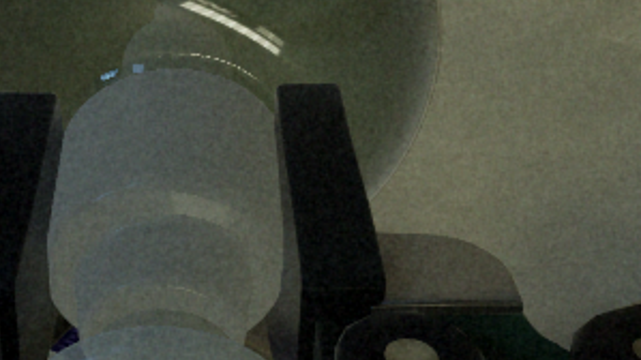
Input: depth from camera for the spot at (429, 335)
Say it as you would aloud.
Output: ninety-two millimetres
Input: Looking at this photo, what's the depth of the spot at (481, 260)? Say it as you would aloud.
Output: one hundred six millimetres
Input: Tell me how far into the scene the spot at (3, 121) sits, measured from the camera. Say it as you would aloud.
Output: one hundred nineteen millimetres
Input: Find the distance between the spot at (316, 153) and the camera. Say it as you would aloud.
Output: one hundred fifteen millimetres
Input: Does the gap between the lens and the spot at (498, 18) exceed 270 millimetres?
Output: yes
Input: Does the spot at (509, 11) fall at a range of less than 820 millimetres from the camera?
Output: yes
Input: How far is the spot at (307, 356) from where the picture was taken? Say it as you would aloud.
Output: one hundred three millimetres
